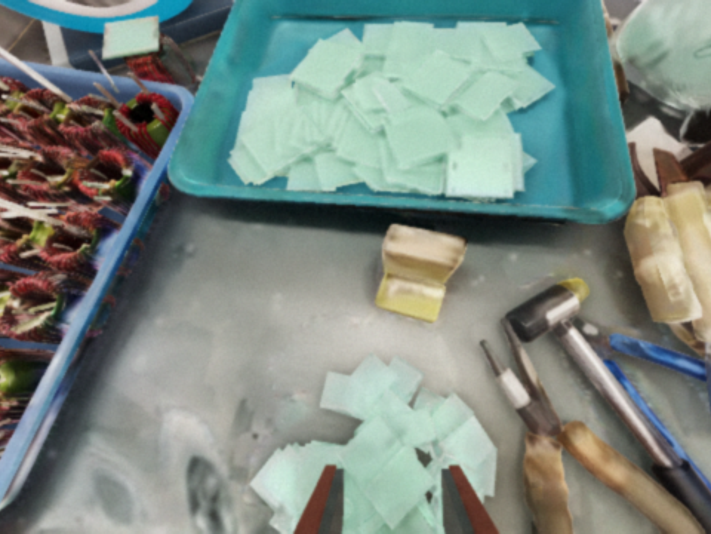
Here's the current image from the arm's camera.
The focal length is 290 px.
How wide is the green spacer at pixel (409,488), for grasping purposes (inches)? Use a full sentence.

The width across the green spacer at pixel (409,488) works out to 1.3 in.

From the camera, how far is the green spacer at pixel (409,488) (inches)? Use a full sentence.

Measured from the camera, the green spacer at pixel (409,488) is 6.4 in away.

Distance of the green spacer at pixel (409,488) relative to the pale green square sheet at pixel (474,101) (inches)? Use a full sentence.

A straight line from the pale green square sheet at pixel (474,101) to the green spacer at pixel (409,488) would be 11.2 in long.

